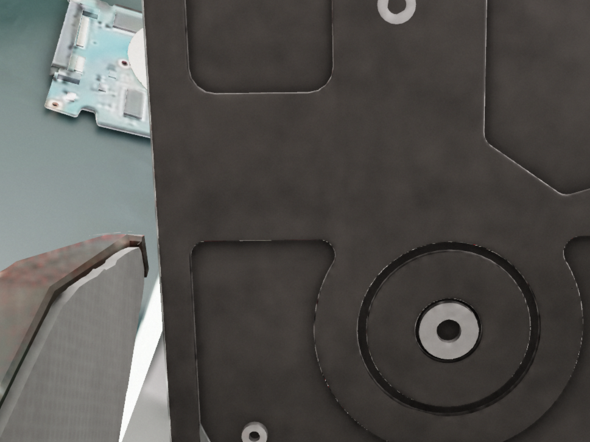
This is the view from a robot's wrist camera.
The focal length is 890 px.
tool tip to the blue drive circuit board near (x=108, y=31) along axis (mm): 244
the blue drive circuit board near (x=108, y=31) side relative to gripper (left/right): left
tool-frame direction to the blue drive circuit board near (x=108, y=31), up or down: down
